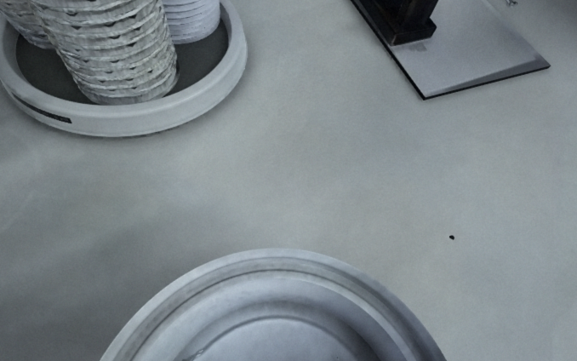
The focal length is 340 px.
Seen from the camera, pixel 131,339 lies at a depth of 9.0 cm.
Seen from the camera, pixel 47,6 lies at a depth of 22.3 cm.
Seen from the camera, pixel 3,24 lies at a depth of 31.7 cm.
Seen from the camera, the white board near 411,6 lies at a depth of 37.4 cm.
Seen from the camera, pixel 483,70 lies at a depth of 40.0 cm.
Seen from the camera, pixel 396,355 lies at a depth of 8.9 cm.
